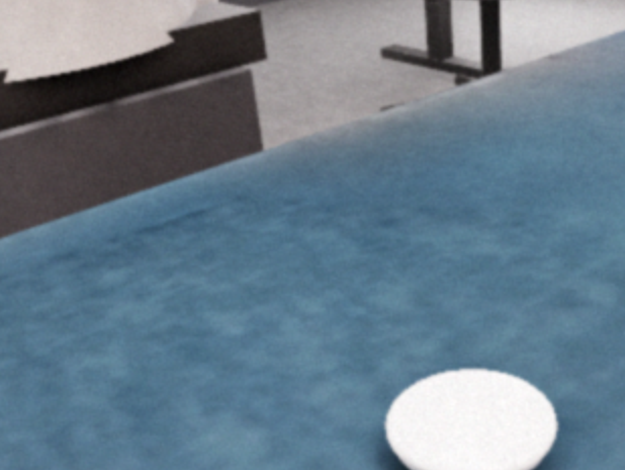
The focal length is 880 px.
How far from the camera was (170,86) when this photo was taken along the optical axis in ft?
1.339

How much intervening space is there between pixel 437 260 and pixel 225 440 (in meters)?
0.079

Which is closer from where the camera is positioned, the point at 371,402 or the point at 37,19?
the point at 371,402

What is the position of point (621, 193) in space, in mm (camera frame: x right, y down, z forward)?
(87, -12, 242)

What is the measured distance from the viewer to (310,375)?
180 millimetres

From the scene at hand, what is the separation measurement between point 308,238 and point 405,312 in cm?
5.0

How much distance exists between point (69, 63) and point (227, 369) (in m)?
0.225

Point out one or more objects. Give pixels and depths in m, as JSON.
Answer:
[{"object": "white disc", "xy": [441, 436], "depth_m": 0.139}]

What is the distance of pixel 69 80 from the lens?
0.382 m

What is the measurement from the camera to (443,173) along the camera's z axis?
271mm

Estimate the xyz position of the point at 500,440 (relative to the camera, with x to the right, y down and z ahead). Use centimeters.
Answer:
(3.0, 3.2, 13.7)

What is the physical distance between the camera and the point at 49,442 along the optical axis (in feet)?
0.560

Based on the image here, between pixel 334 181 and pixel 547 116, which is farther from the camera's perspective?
pixel 547 116

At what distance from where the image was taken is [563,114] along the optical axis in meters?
0.307

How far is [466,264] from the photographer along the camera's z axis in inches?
8.47

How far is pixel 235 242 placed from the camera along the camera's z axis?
24.3cm

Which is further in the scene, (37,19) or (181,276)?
(37,19)

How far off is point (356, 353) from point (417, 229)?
0.060 metres
